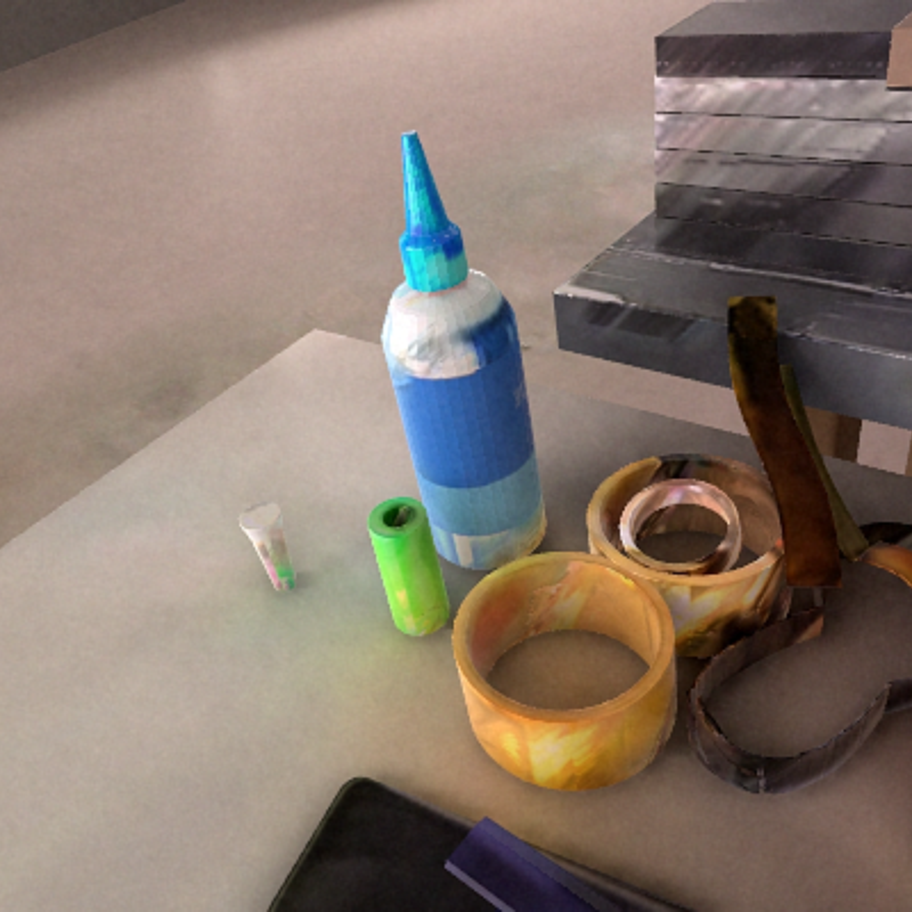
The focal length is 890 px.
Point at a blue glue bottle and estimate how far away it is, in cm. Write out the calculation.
Position in the image: (486, 429)
Opposite edges: (401, 414), (526, 383)
Span in pixels = √((526 - 401)² + (414 - 383)²) = 129 px
Physical span ≈ 5.8 cm
Distance from the camera = focal length × physical span / span in pixels = 890 × 5.8 / 129 = 40.0 cm
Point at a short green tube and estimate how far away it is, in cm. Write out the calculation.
Position in the image: (416, 598)
Opposite edges: (392, 498), (425, 633)
Span in pixels = √((425 - 392)² + (633 - 498)²) = 139 px
Physical span ≈ 6.8 cm
Distance from the camera = focal length × physical span / span in pixels = 890 × 6.8 / 139 = 43.5 cm
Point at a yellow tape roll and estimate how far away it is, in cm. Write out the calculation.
Position in the image: (541, 753)
Opposite edges: (560, 551), (569, 791)
Span in pixels = √((569 - 560)² + (791 - 551)²) = 240 px
Physical span ≈ 9.7 cm
Distance from the camera = focal length × physical span / span in pixels = 890 × 9.7 / 240 = 36.0 cm
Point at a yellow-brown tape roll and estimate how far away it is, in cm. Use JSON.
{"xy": [701, 593], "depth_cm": 35.9}
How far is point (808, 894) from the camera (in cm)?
29.9
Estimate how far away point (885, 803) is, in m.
0.317
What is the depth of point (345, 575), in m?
0.470
